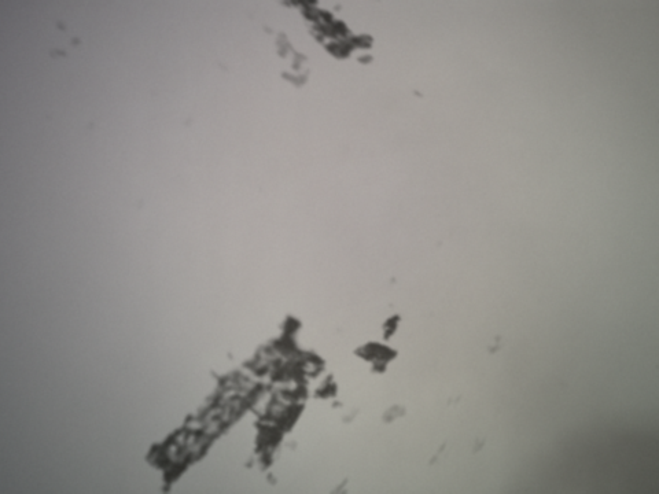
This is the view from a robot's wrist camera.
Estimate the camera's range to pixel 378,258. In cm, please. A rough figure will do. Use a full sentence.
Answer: The z-distance from the camera to pixel 378,258 is 25 centimetres.
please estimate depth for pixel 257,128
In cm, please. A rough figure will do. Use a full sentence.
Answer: Pixel 257,128 sits 23 centimetres from the camera.
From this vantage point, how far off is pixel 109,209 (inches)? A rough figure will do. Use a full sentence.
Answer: Looking through the camera, pixel 109,209 is about 9 inches away.
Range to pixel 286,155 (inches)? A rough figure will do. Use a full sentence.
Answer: Pixel 286,155 sits 9 inches from the camera.
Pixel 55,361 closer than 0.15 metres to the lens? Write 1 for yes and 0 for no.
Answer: 0
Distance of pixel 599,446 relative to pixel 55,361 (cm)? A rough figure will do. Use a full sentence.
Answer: Going straight from pixel 55,361 to pixel 599,446 covers 15 centimetres.
